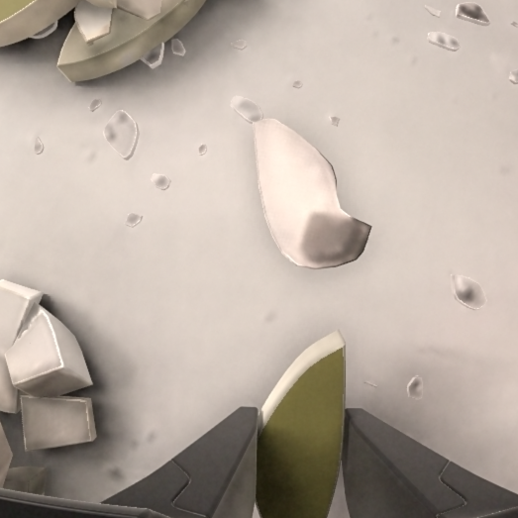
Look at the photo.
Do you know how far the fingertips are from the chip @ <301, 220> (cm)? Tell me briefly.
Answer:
I'd put it at 5.0 centimeters.
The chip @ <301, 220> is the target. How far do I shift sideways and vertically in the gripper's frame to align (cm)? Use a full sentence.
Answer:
It's 0.2 centimeters to the right and 4.4 centimeters up in the gripper's frame.
